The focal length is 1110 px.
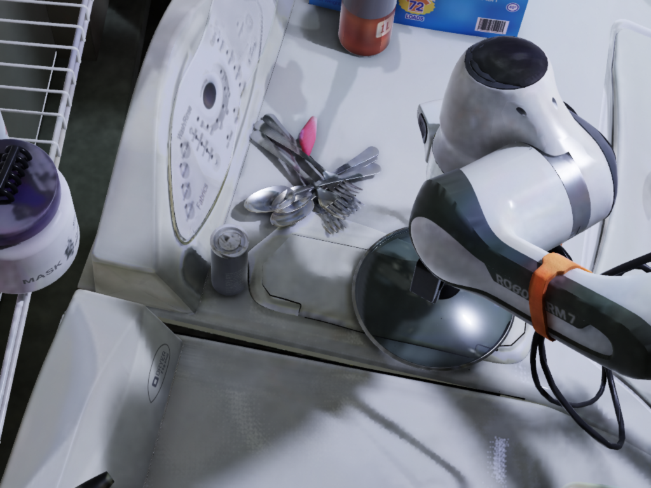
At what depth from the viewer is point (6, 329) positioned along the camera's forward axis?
7.223 ft

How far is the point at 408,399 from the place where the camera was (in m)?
1.229

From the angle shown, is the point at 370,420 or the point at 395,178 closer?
the point at 370,420

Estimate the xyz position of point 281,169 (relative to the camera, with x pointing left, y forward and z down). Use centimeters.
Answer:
(5.4, 137.0, -9.2)

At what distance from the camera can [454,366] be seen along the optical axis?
1231mm

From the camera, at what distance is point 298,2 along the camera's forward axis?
1507mm

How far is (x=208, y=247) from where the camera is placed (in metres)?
1.294

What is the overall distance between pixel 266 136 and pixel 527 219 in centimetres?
56.1

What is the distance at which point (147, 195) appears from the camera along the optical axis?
120.3cm

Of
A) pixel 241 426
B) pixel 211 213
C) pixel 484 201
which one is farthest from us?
pixel 211 213

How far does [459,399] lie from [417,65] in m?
0.468

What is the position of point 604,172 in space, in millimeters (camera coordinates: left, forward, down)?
(-229, 915, -59)

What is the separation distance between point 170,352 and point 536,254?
20.43 inches

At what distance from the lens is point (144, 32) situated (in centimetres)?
266.2

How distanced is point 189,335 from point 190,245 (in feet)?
0.337

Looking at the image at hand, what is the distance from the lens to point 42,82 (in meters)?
2.416

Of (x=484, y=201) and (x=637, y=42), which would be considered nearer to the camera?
(x=484, y=201)
